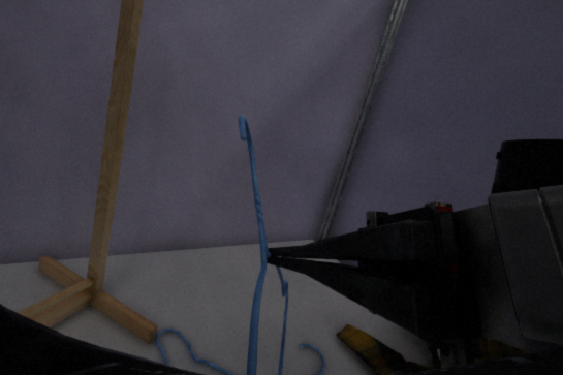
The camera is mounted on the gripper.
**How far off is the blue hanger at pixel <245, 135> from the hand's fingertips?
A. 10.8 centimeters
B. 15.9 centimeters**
A. 10.8 centimeters

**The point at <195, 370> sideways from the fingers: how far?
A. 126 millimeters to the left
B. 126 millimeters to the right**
A. 126 millimeters to the left

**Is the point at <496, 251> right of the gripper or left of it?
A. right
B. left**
A. right

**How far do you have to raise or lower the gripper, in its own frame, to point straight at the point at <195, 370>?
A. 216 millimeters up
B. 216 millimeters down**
B. 216 millimeters down

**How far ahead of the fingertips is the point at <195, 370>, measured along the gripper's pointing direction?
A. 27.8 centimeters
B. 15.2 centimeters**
A. 27.8 centimeters

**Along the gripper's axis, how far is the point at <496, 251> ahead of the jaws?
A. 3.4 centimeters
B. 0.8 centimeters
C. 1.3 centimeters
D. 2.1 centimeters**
A. 3.4 centimeters

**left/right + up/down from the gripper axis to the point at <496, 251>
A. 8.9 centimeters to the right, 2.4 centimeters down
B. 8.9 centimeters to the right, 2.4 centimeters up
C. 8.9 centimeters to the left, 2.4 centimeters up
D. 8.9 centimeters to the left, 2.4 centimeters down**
B. 8.9 centimeters to the right, 2.4 centimeters up

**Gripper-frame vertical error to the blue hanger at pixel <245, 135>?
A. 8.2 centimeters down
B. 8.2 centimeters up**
B. 8.2 centimeters up

